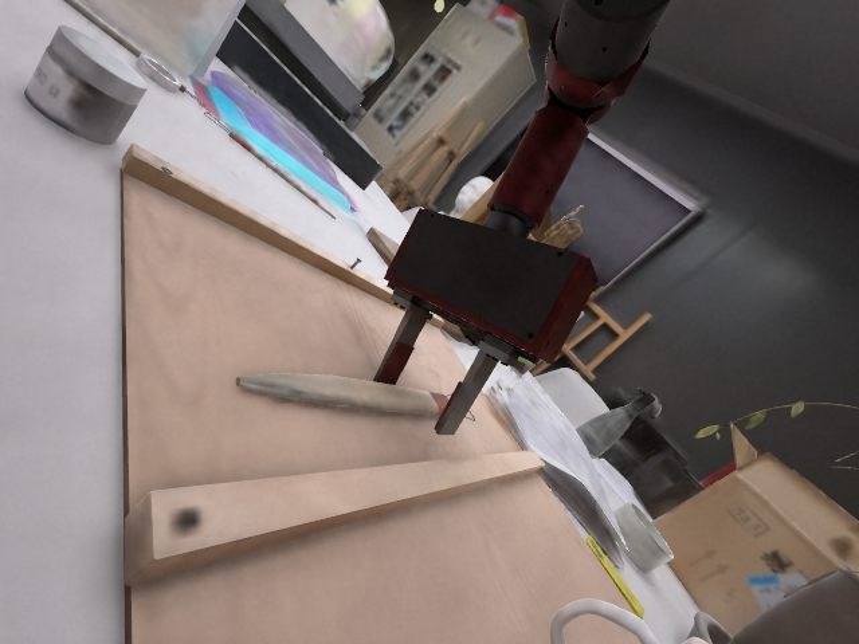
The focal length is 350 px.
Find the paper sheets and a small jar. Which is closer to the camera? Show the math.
Paper sheets: pixel (548, 421), depth: about 65.8 cm
Small jar: pixel (65, 97), depth: about 23.3 cm
Compare the depths: 23.3 < 65.8
Answer: small jar
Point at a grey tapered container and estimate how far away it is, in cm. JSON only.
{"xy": [615, 425], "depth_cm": 86.7}
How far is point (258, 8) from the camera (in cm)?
95.7
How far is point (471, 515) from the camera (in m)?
0.276
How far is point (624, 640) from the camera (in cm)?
31.9
